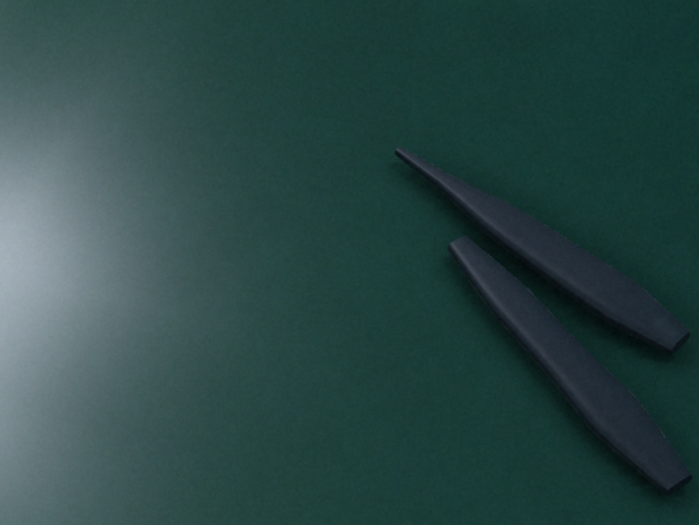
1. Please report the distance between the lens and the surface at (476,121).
33.7 cm.
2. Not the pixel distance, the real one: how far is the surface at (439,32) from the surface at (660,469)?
13.2 cm.
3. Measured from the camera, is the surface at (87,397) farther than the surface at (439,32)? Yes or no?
No.
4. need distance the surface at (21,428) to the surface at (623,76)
15.7 cm.
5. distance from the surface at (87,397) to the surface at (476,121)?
10.8 cm.
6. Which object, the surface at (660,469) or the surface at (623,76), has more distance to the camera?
The surface at (623,76).
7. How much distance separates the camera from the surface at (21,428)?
30.1 cm.
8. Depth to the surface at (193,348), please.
30.7 cm.
